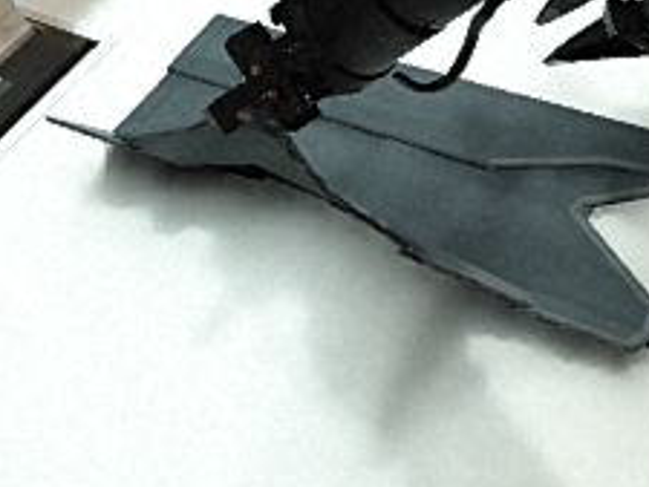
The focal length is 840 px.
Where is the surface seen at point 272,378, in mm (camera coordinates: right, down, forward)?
(-33, 84, 523)

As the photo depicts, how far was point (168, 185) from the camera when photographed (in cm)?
62.9

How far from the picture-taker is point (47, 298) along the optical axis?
57.5 cm

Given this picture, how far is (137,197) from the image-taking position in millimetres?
625

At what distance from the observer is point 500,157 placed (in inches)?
23.80

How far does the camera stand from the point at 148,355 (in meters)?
0.541

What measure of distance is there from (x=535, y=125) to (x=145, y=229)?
0.295 metres

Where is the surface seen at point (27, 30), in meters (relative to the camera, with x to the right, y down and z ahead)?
(-0.282, -0.202, 0.771)

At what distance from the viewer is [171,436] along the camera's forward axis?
1.658ft

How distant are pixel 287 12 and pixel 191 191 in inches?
9.21

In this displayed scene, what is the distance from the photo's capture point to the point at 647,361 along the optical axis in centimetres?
51.1

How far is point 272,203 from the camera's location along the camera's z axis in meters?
0.610

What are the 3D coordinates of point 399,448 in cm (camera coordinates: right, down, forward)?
(4.3, 11.8, 49.0)

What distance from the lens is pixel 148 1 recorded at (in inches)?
30.42
